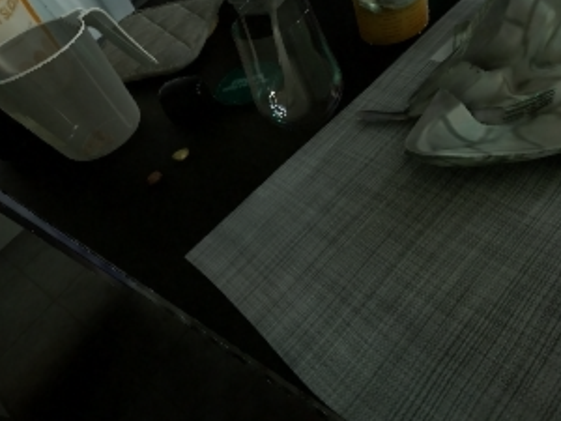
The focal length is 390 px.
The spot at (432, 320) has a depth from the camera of 24 centimetres.
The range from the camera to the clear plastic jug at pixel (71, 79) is 44 centimetres.
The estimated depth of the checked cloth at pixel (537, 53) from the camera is 32 centimetres.
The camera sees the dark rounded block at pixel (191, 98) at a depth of 47 centimetres.
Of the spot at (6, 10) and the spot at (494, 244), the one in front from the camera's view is the spot at (494, 244).
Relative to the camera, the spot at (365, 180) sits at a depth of 34 centimetres.
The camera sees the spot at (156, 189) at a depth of 44 centimetres.
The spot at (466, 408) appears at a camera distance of 20 centimetres.
